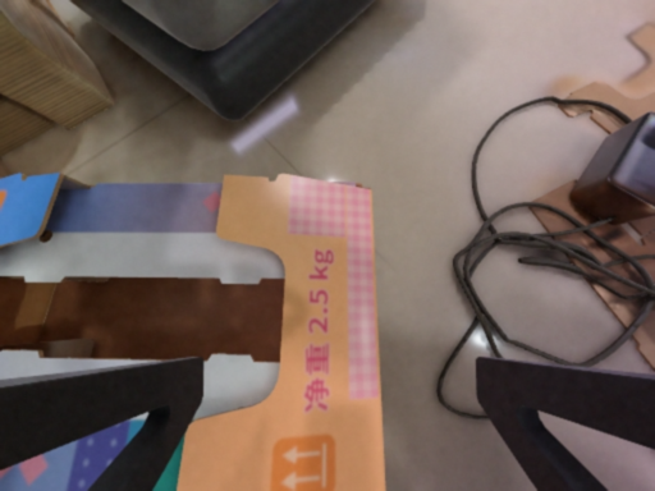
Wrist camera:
Input: In this picture, how far from the camera is the black cables located at column 647, row 308? Give it in centimetres.
Output: Approximately 23.8 centimeters.
Input: Camera-to-spot at column 284, row 368 range? Give it in centimetres.
Output: Approximately 15.1 centimeters.
Input: how far apart the spot at column 1, row 243 and the black cables located at column 647, row 308
Give it in centimetres.
Output: Approximately 64.5 centimeters.
Input: Which is at a greater distance from the camera, the spot at column 394, row 177 or the spot at column 353, row 334?
Output: The spot at column 394, row 177.
